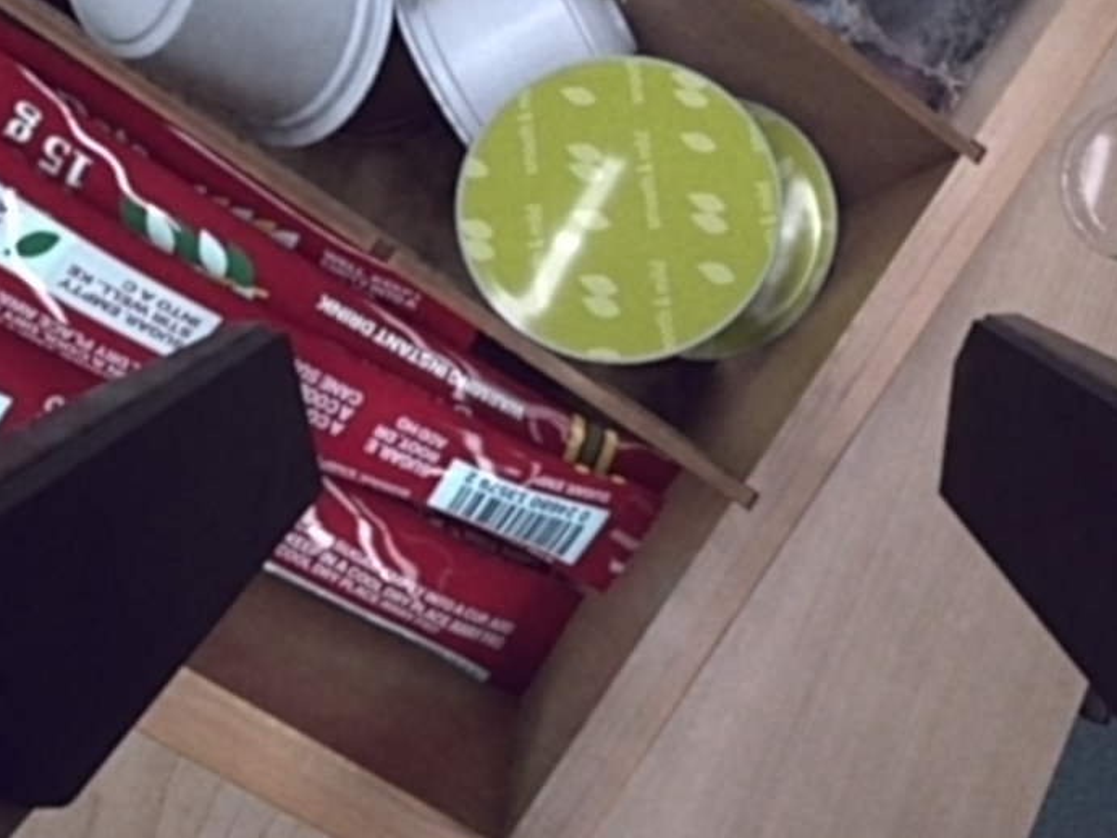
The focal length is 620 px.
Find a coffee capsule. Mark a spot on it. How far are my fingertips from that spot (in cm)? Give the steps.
Where the fingertips would meet: at (626, 410), depth ≈ 7.8 cm
Coffee capsule: at (600, 269), depth ≈ 10.0 cm
Ahead = object depth − fingertip depth = 10.0 − 7.8 = 2.2 cm
Right of the fingertips ≈ -0.5 cm
Down from the fingertips ≈ -2.1 cm
Straight-line distance = √(ahead² + right² + down²) = √(2.2² + (-0.5)² + (-2.1)²) = 3.1 cm
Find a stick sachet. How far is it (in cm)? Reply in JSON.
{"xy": [78, 264], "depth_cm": 9.7}
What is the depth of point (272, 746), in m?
0.094
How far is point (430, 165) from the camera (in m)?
0.158
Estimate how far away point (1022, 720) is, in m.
0.190
